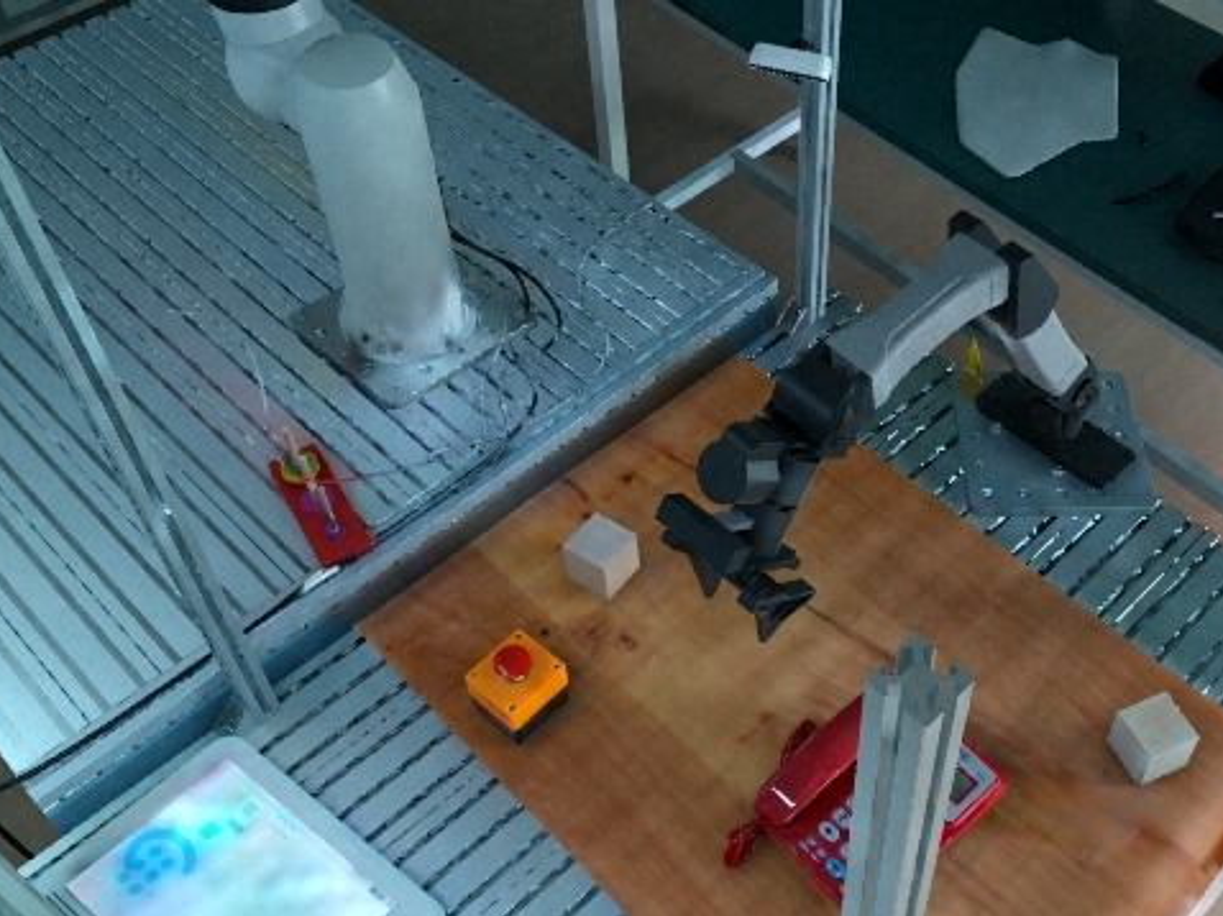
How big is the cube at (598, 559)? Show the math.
Physical span ~ 8.2 cm
Opposite edges: (579, 583), (624, 529)
Span in the image = sqrt((624 - 579)**2 + (583 - 529)**2) = 70 px
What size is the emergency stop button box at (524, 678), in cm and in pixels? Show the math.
Physical span ~ 9.3 cm
Opposite edges: (486, 717), (549, 654)
Span in the image = sqrt((549 - 486)**2 + (717 - 654)**2) = 89 px
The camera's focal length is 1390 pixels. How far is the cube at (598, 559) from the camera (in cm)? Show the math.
Depth = focal length * physical span / span in the image = 1390 * 8.2 / 70 = 162.8 cm
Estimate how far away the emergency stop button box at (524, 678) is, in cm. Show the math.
Depth = focal length * physical span / span in the image = 1390 * 9.3 / 89 = 145.2 cm
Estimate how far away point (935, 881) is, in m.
1.352
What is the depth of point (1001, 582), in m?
1.584
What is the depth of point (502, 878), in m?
1.355
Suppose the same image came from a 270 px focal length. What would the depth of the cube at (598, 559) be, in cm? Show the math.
Depth = focal length * physical span / span in the image = 270 * 8.2 / 70 = 31.6 cm
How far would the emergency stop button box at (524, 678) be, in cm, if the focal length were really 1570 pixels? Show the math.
Depth = focal length * physical span / span in the image = 1570 * 9.3 / 89 = 164.1 cm
